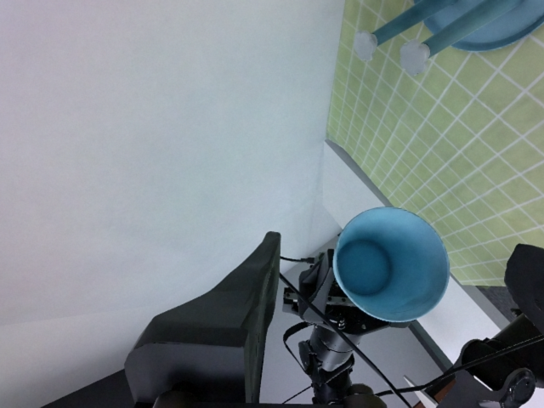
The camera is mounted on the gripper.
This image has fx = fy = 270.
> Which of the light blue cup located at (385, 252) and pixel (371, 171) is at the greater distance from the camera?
pixel (371, 171)
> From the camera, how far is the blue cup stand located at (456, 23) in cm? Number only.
24.1
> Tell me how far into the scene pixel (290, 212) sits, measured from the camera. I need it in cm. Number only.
144.5
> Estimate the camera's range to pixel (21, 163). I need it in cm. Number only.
38.8
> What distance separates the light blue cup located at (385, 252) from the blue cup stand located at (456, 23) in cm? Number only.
22.5
